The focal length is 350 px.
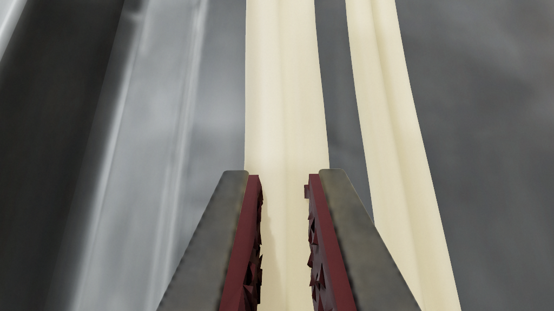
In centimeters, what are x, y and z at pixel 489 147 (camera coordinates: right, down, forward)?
(7.9, -0.3, 12.9)

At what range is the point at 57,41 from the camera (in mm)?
121

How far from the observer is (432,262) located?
0.336 ft

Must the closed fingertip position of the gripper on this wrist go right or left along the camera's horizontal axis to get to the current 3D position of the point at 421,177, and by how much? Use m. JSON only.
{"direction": "right", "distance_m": 0.046}

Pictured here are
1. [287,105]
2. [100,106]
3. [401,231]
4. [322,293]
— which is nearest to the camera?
[322,293]

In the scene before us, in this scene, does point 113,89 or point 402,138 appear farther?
point 113,89

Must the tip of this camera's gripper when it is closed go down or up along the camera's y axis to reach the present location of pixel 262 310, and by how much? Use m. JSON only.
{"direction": "down", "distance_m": 0.017}

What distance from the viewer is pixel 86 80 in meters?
0.133

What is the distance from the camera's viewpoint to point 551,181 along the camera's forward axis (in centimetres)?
12.3

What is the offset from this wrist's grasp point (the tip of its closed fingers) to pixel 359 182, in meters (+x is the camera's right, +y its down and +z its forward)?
(0.028, -0.002, 0.049)

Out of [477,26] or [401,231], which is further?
[477,26]

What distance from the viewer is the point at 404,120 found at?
0.405ft

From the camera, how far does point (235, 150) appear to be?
13.0 centimetres

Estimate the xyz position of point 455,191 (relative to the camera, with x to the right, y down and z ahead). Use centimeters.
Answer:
(6.3, 1.3, 12.2)

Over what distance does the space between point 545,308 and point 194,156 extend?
0.125m

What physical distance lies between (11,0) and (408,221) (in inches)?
5.64

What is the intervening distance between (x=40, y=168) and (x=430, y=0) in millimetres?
174

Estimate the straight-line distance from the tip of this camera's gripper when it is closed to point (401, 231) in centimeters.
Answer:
5.0

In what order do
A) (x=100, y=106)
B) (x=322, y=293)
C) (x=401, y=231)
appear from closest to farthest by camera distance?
(x=322, y=293) < (x=401, y=231) < (x=100, y=106)

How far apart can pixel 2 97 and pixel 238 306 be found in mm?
103

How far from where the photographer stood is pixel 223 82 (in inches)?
5.64

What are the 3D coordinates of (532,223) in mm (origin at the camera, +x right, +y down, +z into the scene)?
(86, 23, 117)

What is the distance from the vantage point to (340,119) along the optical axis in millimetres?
135

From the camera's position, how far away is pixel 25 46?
10.8 centimetres

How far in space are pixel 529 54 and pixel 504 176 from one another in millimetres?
61

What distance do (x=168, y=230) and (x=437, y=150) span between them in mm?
102
